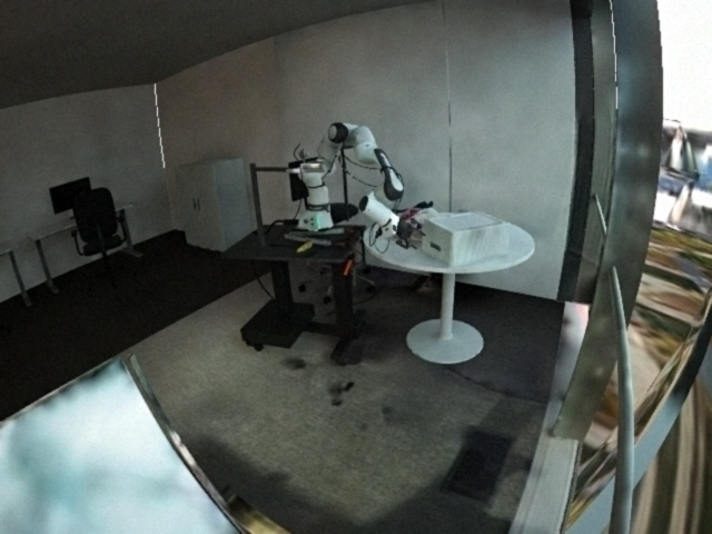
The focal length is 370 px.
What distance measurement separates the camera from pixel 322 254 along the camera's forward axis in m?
1.95

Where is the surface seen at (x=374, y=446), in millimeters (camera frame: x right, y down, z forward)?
(87, 851, 1604)

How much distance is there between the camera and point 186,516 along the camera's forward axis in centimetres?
69.4

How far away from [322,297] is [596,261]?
7.463 ft

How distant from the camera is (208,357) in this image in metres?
2.32

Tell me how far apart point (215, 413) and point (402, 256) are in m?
1.33

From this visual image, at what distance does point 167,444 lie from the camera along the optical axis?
73.7 cm

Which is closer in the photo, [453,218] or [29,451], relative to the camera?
[29,451]

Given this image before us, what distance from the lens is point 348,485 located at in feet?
4.59

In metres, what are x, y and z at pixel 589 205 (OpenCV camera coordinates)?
(1.747, -0.463, 2.356)

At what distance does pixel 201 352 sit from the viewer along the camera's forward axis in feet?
7.82

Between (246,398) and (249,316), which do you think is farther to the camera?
(249,316)

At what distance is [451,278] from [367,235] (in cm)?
56.8

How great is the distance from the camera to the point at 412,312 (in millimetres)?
2770

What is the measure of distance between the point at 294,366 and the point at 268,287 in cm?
124.9

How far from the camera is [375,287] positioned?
319.9cm

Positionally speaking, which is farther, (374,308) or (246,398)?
(374,308)

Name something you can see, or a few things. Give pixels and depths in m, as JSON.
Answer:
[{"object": "white storage container", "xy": [490, 241], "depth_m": 1.707}, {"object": "stool", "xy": [302, 288], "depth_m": 3.158}]
